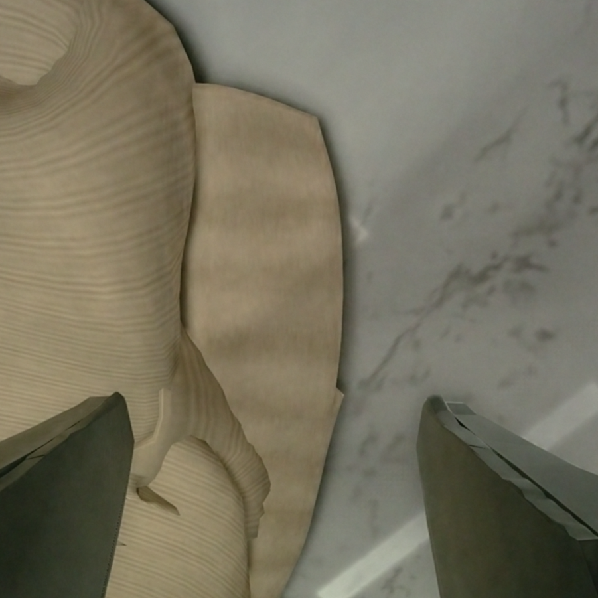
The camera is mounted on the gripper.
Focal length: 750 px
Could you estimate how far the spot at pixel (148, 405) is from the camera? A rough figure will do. 5 in
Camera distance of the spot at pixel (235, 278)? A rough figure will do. 5 in
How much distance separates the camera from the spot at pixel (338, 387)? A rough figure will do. 5 in
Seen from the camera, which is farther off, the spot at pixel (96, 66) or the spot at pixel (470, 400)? the spot at pixel (470, 400)
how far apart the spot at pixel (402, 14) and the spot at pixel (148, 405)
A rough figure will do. 3 in
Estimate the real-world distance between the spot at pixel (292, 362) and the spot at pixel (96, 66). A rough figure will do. 2 in
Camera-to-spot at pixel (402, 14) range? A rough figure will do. 5 in
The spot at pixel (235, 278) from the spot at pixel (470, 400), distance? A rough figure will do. 2 in
